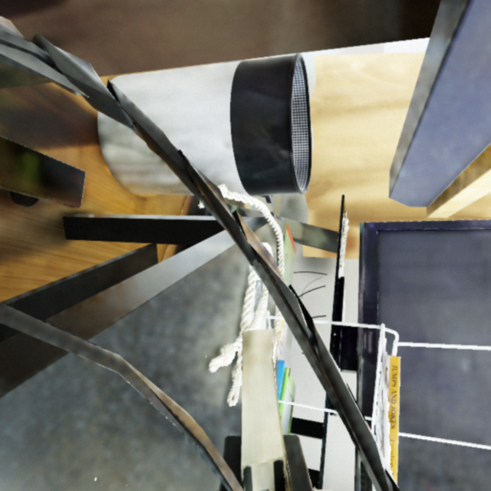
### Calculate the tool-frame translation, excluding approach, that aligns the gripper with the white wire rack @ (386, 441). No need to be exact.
0.14 m to the right and 0.14 m down

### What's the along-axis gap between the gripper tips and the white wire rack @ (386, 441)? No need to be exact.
0.24 m

